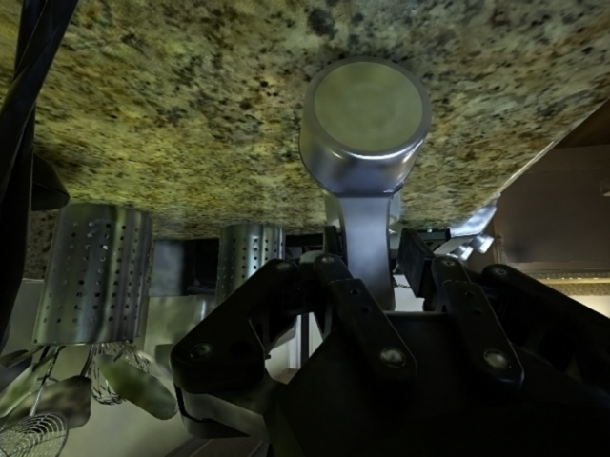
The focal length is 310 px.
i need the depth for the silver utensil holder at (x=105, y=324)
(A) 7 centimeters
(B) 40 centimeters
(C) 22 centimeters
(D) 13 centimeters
(B)
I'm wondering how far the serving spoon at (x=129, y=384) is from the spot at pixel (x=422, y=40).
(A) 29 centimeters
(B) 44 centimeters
(B)
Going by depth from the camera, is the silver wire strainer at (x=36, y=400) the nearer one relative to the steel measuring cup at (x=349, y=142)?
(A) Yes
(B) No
(B)
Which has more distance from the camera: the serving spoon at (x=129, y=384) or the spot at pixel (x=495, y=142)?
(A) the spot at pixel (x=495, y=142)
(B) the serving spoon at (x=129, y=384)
(B)
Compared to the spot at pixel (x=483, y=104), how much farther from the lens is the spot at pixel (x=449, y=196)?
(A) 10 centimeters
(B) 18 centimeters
(B)
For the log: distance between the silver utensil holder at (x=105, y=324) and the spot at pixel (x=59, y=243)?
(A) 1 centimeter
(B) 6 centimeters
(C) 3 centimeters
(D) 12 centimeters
(D)
